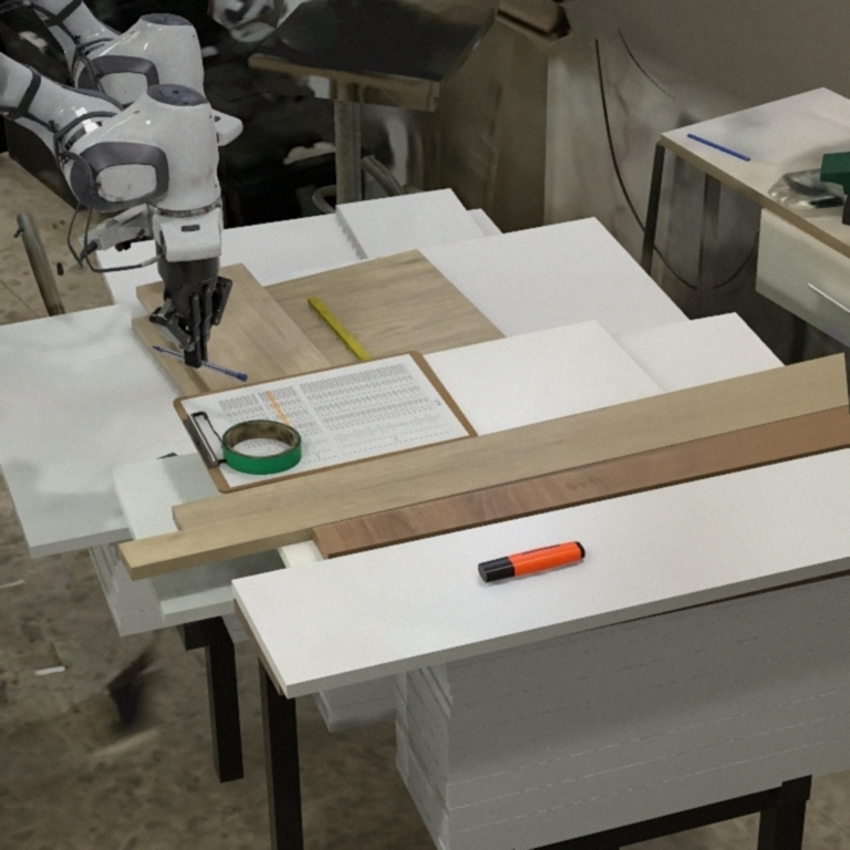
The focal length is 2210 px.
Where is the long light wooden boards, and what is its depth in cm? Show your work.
Location: (200, 529)
Opposite edges: (118, 551), (846, 384)
Apparent span = √((846 − 118)² + (551 − 384)²) = 747 px
True span ≈ 91.4 cm
Depth = focal length × true span / apparent span = 2210 × 91.4 / 747 = 270.4 cm
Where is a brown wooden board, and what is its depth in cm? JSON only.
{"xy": [574, 485], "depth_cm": 252.7}
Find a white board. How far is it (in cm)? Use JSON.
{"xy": [302, 639], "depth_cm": 229.6}
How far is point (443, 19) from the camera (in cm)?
450.9
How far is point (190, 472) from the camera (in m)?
2.695
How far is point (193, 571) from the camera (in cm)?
251.9
